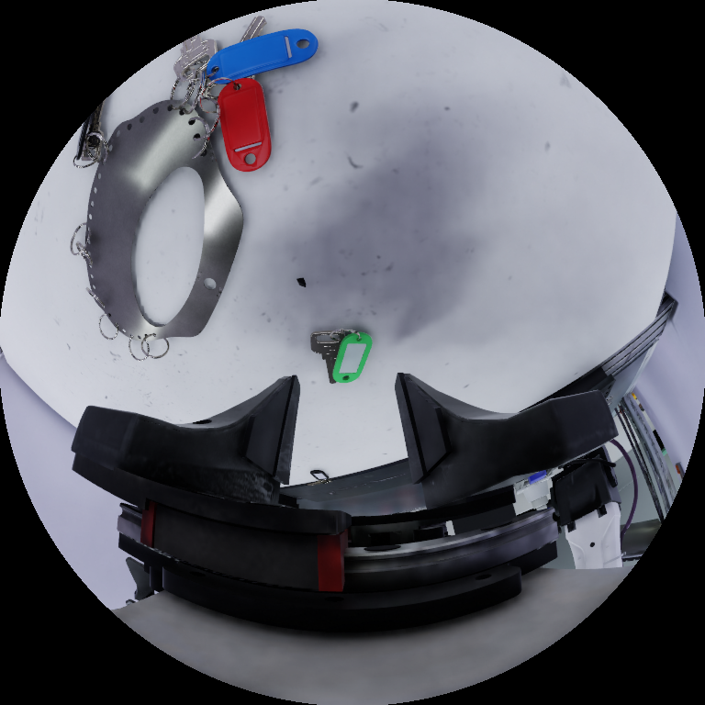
farther of the spot at (399, 580) and the large silver keyring plate seen at (178, 150):
the large silver keyring plate seen at (178, 150)
depth of the key seen at (342, 363):
17 centimeters
spatial distance the key seen at (342, 363) to the large silver keyring plate seen at (178, 150):
16 centimeters
true distance the spot at (336, 488) to the spot at (121, 404):
38 centimeters
the spot at (524, 309) depth value:
15 centimeters
